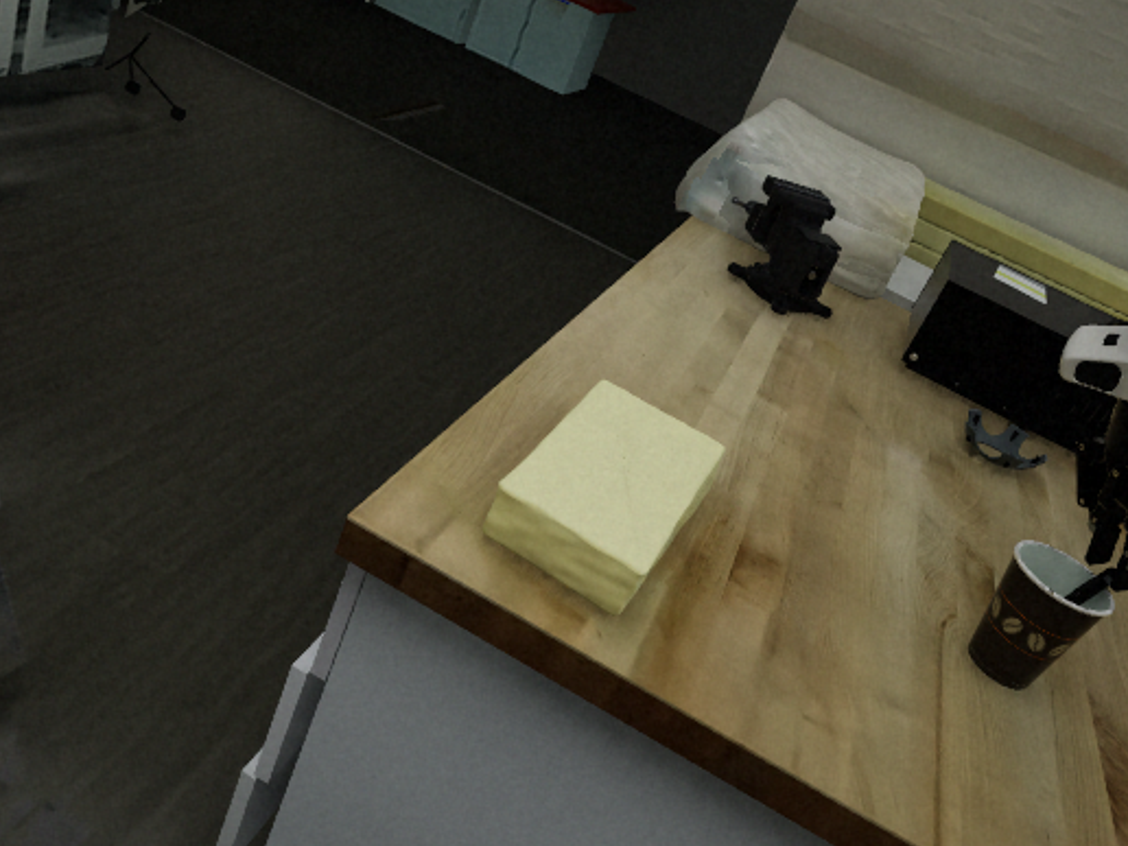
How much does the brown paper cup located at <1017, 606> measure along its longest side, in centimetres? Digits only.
12.7
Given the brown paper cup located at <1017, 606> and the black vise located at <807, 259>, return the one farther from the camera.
black vise
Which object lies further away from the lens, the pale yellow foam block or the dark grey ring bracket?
dark grey ring bracket
